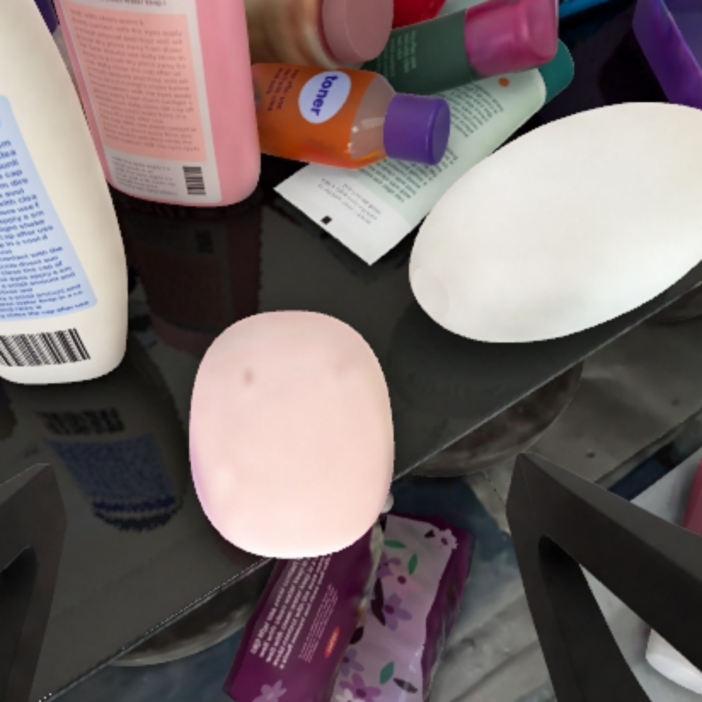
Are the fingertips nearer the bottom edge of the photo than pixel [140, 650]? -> no
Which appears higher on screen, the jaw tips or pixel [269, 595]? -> the jaw tips
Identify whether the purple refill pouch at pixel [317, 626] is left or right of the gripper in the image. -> right
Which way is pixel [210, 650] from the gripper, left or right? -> left
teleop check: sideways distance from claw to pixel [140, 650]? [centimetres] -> 8.6 cm to the left
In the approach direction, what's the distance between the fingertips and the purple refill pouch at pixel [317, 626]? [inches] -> 6.8 in
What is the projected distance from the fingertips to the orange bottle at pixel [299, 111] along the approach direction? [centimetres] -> 19.0 cm
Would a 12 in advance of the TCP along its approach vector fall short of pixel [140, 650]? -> no
